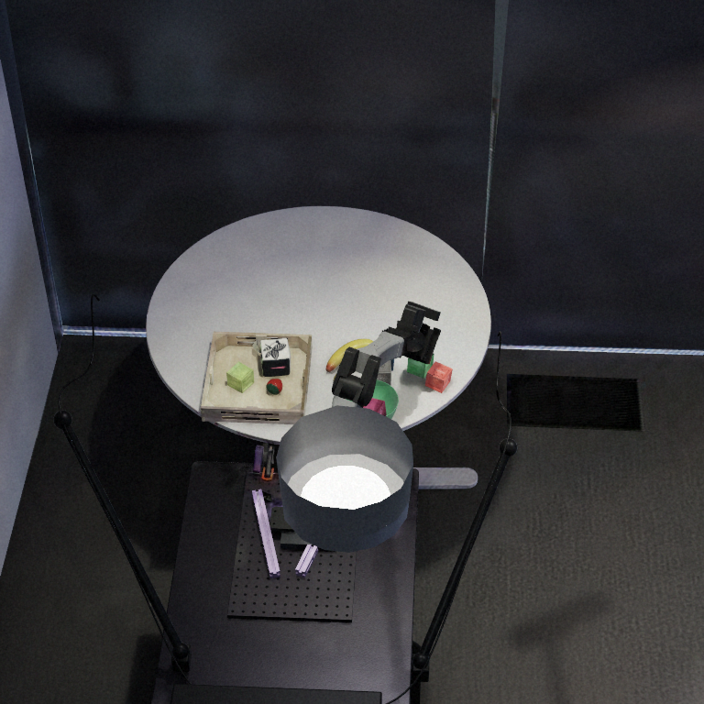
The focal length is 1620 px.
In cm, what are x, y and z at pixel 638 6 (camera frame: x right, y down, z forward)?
(82.6, -99.5, 466.7)

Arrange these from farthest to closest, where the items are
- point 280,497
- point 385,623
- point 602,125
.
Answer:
point 602,125
point 280,497
point 385,623

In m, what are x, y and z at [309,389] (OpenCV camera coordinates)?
(-0.119, 0.103, 4.504)

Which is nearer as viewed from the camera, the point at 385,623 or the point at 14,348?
the point at 385,623

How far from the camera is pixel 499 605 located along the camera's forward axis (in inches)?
192.22

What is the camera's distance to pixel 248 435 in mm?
4386

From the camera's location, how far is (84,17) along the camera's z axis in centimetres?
479.4

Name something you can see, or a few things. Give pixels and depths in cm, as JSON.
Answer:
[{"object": "orange block", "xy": [435, 377], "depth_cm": 445.6}, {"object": "lime green block", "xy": [240, 379], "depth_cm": 445.0}]

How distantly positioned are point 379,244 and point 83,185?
3.376 feet

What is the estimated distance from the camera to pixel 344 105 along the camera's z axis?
4.976 metres

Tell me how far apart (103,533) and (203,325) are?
2.759 feet

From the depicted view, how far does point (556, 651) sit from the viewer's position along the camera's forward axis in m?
4.764

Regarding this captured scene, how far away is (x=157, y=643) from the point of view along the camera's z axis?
4796 mm

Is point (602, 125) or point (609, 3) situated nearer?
point (609, 3)

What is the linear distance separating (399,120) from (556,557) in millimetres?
1438

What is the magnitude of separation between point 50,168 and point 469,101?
4.481ft

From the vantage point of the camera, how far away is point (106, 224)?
211.17 inches

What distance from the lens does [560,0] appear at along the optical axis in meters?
4.664
